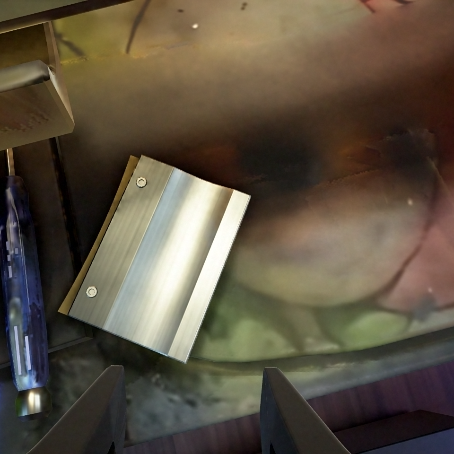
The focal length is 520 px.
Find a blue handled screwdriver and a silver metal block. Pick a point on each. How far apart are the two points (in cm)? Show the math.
Blue handled screwdriver: at (15, 292), depth: about 17.8 cm
Silver metal block: at (157, 305), depth: about 17.8 cm
Offset across the image: about 4.9 cm
Depth offset = 17.8 - 17.8 = 0.0 cm
Straight-line distance = sqrt(offset across the image^2 + depth offset^2) = sqrt(4.9^2 + 0.0^2) = 4.9 cm
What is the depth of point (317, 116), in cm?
21.2
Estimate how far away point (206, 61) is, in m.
0.22
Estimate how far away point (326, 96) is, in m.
0.21
